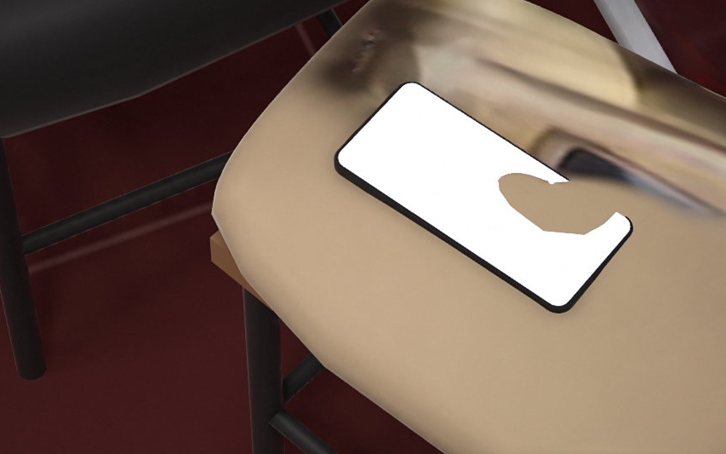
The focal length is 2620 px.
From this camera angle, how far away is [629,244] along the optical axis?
143.9 cm

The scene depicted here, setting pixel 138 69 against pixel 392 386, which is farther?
pixel 138 69

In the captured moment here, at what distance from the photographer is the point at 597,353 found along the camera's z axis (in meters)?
1.410

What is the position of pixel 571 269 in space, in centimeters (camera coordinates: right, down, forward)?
(11.4, 2.3, 142.8)

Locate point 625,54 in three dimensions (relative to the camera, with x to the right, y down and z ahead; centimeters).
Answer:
(15.3, -10.1, 152.2)

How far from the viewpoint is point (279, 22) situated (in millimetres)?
1610

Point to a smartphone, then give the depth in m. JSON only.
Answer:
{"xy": [397, 154], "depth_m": 1.467}

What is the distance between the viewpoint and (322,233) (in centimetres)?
145.6

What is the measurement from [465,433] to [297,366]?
327mm

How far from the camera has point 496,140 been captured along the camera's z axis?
147.3 centimetres

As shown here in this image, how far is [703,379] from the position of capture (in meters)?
1.408

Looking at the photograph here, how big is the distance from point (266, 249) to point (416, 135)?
10.6 centimetres

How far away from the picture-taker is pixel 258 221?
1470mm

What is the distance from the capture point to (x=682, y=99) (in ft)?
4.938

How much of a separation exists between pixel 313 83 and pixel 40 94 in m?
0.165

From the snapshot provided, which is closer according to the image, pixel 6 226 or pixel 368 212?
pixel 368 212

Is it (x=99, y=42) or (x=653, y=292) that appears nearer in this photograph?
(x=653, y=292)

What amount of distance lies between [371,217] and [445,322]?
0.076 metres
